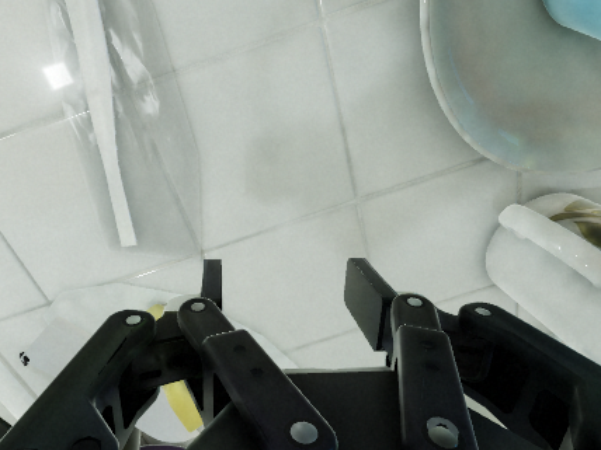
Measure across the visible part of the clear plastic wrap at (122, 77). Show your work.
Physical size ~ 6.2 cm
Edges: (60, 96), (169, 63)
Size in the image = sqrt((169 - 60)**2 + (96 - 63)**2) = 114 px
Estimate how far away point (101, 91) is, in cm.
21.0
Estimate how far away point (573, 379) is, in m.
0.092
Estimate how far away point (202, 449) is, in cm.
7.4
